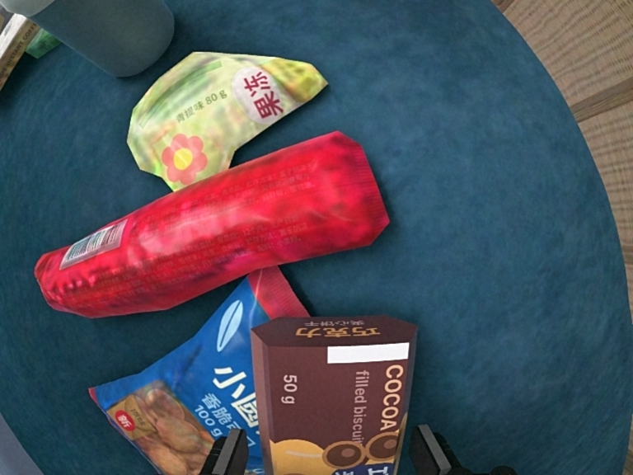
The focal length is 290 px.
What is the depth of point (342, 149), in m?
0.129
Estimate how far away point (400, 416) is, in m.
0.104
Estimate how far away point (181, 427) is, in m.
0.141
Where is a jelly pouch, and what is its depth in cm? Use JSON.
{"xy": [199, 136], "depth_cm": 14.5}
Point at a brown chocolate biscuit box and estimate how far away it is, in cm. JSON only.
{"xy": [314, 364], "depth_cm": 10.2}
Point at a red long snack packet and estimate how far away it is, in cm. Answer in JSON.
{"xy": [208, 226], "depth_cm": 12.0}
